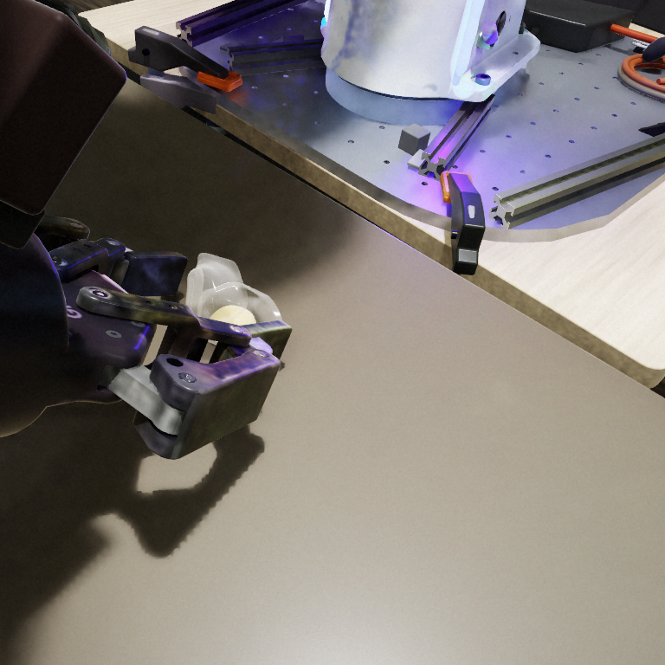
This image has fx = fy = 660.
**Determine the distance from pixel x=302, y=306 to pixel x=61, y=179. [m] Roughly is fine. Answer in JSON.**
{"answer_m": 0.22}

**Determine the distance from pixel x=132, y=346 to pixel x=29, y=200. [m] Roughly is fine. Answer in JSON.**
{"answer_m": 0.09}

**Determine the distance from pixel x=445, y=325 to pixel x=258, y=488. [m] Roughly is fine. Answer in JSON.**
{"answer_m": 0.14}

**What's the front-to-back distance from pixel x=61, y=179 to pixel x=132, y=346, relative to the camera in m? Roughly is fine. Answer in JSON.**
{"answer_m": 0.08}

